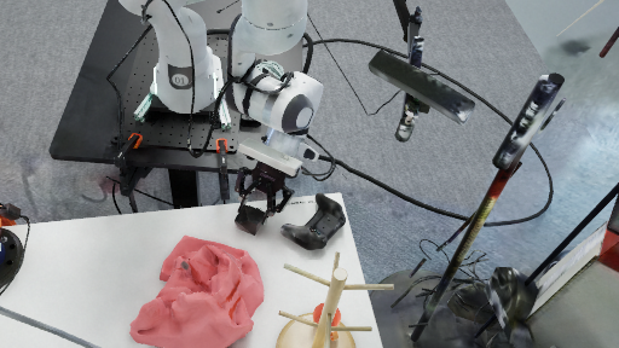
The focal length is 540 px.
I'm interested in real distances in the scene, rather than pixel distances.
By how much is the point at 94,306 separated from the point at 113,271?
8.4cm

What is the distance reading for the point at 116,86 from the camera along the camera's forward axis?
4.491ft

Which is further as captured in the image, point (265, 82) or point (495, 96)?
point (495, 96)

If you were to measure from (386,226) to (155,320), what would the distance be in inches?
50.57

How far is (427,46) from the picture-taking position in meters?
2.91

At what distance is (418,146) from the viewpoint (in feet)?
8.10

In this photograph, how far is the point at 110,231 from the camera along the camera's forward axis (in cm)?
122.6

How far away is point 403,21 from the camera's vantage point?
1.21m

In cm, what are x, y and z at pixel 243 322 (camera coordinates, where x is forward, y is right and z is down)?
(105.9, -13.0, 29.2)

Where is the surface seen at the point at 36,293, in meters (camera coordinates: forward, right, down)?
(1.122, -0.569, 0.249)

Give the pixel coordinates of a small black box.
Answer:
(250, 219)

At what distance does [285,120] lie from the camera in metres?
1.08

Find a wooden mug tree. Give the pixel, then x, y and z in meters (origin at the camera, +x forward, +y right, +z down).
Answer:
(298, 336), at (1.109, -0.024, 0.335)

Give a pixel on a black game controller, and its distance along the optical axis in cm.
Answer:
(317, 235), 122.3 cm

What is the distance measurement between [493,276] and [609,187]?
3.678 feet

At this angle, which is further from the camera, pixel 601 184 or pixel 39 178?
pixel 601 184

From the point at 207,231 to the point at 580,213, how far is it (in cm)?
177.8

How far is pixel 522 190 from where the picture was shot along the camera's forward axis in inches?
93.49

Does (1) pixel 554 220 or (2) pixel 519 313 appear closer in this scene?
(2) pixel 519 313

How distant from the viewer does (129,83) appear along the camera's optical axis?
1422 mm

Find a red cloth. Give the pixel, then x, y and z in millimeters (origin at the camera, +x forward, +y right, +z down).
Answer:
(200,272), at (1098, -223, 201)
